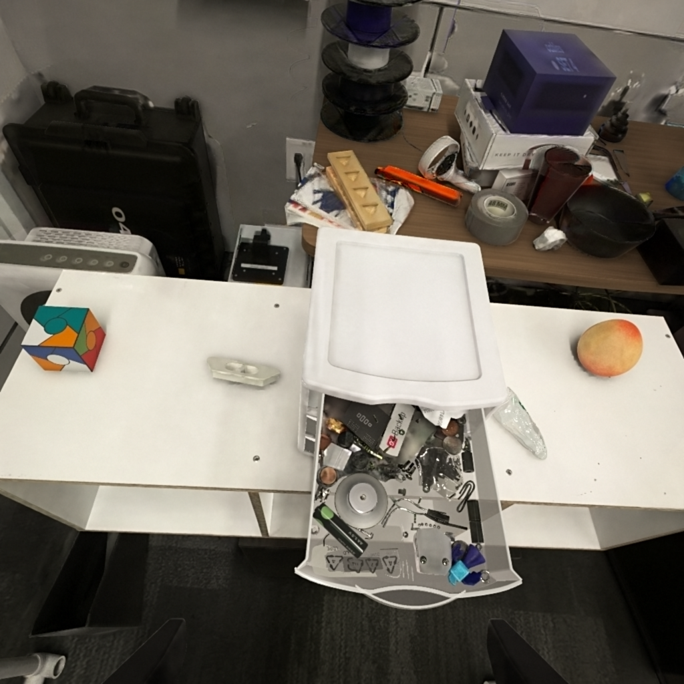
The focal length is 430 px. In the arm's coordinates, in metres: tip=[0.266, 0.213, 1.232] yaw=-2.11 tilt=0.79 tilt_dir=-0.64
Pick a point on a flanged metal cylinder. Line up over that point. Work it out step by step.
Flanged metal cylinder: at (369, 502)
Where the gripper would land: (296, 626)
Error right in the image ≈ 0.045 m
Error up in the image ≈ 0.086 m
Image right, in the arm's axes = (cos(yaw), sin(yaw)) = (cos(-2.11), sin(-2.11)) = (-0.513, -0.858)
Image up, in the arm's axes = (-sin(yaw), cos(yaw)) = (0.858, -0.513)
Move = error right · image right + error up · image up = 0.045 · (-0.513, -0.858) + 0.086 · (0.858, -0.513) = (0.051, -0.083) m
New position = tip + move = (0.266, 0.213) + (0.051, -0.083) = (0.317, 0.130) m
Length of the move = √(0.051² + (-0.083)²) = 0.097 m
Already lined up (within 0.02 m)? 0.097 ≥ 0.02, so no
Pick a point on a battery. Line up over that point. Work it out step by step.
Battery: at (324, 511)
Where the gripper would land: (296, 626)
Error right in the image ≈ 0.008 m
Error up in the image ≈ 0.080 m
Image right, in the arm's axes = (cos(yaw), sin(yaw)) = (cos(-2.11), sin(-2.11)) = (-0.513, -0.858)
Image up, in the arm's axes = (-sin(yaw), cos(yaw)) = (0.858, -0.513)
Move = error right · image right + error up · image up = 0.008 · (-0.513, -0.858) + 0.080 · (0.858, -0.513) = (0.065, -0.048) m
New position = tip + move = (0.266, 0.213) + (0.065, -0.048) = (0.331, 0.165) m
Length of the move = √(0.065² + (-0.048)²) = 0.081 m
Already lined up (within 0.02 m)? 0.081 ≥ 0.02, so no
